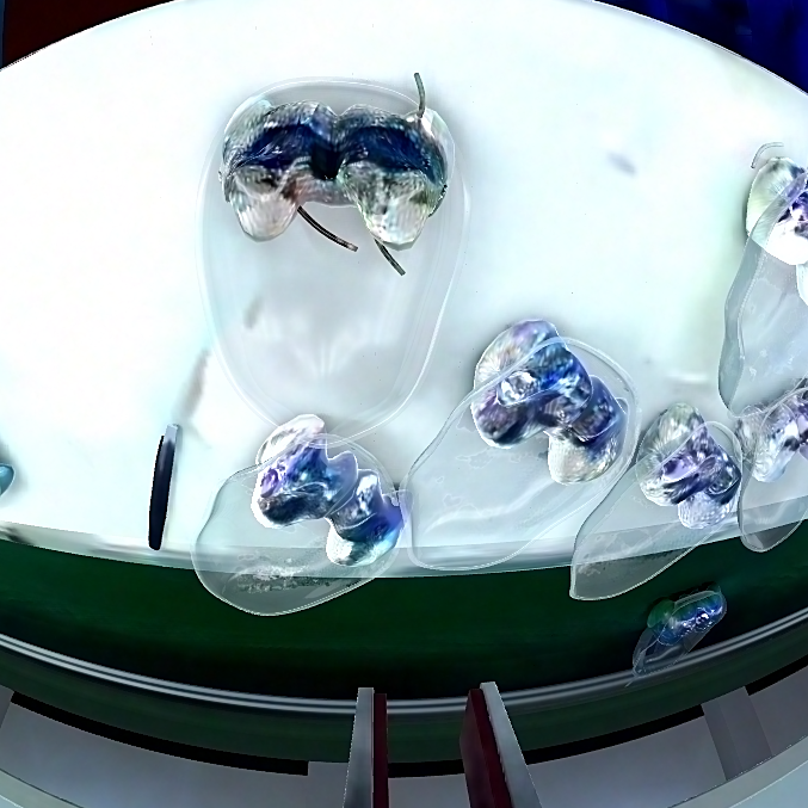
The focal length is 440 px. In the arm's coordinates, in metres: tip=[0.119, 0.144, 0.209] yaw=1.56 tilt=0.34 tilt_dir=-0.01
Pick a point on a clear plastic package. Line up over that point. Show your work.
Clear plastic package: pixel (284, 287)
Going straight down, the gripper lands at: (399, 392)
Error right in the image ≈ -0.055 m
Error up in the image ≈ 0.058 m
Image right, in the arm's axes = (cos(yaw), sin(yaw)) = (cos(1.56), sin(1.56)) = (0.011, 1.000)
Image up, in the arm's axes = (-sin(yaw), cos(yaw)) = (-1.000, 0.011)
Move = error right · image right + error up · image up = -0.055 · (0.011, 1.000) + 0.058 · (-1.000, 0.011) = (-0.059, -0.054) m
New position = tip + move = (0.119, 0.144) + (-0.059, -0.054) = (0.060, 0.090) m
Distance to move = √((-0.059)² + (-0.054)²) = 0.080 m
Lined up before moving (within 0.02 m)? 0.080 ≥ 0.02, so no
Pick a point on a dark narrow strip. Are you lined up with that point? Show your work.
Dark narrow strip: pixel (167, 443)
Going straight down, the gripper lands at: (399, 392)
Error right in the image ≈ -0.137 m
Error up in the image ≈ -0.031 m
Image right, in the arm's axes = (cos(yaw), sin(yaw)) = (cos(1.56), sin(1.56)) = (0.011, 1.000)
Image up, in the arm's axes = (-sin(yaw), cos(yaw)) = (-1.000, 0.011)
Move = error right · image right + error up · image up = -0.137 · (0.011, 1.000) + (-0.031) · (-1.000, 0.011) = (0.029, -0.137) m
New position = tip + move = (0.119, 0.144) + (0.029, -0.137) = (0.148, 0.007) m
Distance to move = √(0.029² + (-0.137)²) = 0.140 m
Lined up (within 0.02 m)? 0.140 ≥ 0.02, so no
